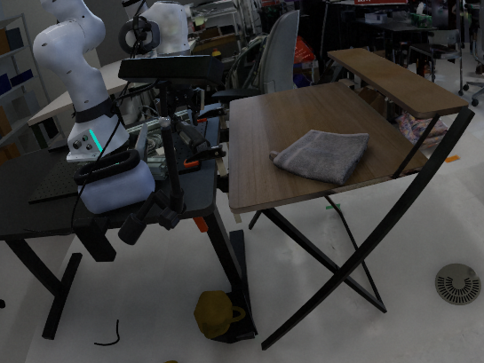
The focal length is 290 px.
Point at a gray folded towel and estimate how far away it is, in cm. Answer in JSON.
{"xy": [344, 153], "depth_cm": 62.9}
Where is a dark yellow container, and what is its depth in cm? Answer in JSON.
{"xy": [213, 315], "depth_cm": 88.1}
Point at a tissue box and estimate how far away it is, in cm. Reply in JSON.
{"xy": [420, 18], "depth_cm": 161.3}
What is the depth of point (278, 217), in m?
0.598
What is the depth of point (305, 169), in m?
0.607
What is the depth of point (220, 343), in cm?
91.4
